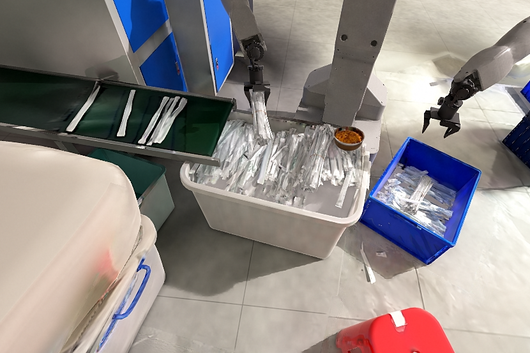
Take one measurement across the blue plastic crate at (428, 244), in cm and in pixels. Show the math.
Actual size ≈ 57.7 cm
Edges: (398, 246), (445, 153)
Size in the image = √((445 − 398)² + (246 − 153)²) = 104 px
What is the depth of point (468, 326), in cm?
119.8
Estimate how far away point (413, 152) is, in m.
1.623
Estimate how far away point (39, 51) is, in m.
1.267
